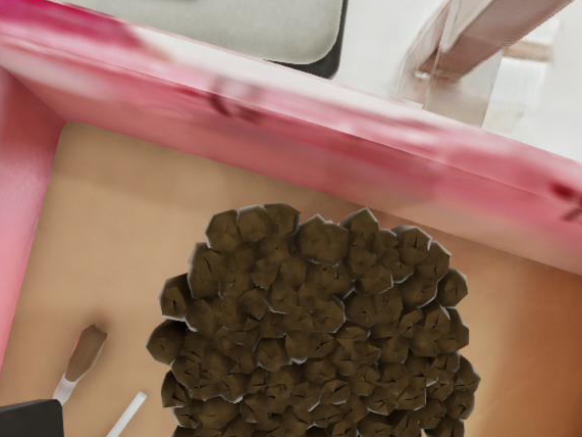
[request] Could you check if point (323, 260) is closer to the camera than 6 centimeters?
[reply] nope
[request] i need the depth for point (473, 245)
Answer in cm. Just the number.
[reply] 13.5
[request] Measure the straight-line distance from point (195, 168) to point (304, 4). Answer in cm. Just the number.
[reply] 37.0
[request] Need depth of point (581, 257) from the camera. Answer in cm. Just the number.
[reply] 12.0
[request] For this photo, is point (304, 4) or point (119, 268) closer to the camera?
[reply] point (119, 268)
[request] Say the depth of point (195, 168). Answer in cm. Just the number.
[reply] 13.6
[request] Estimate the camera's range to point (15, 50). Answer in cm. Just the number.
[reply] 9.8
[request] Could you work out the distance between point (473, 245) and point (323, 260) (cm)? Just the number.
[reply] 7.3
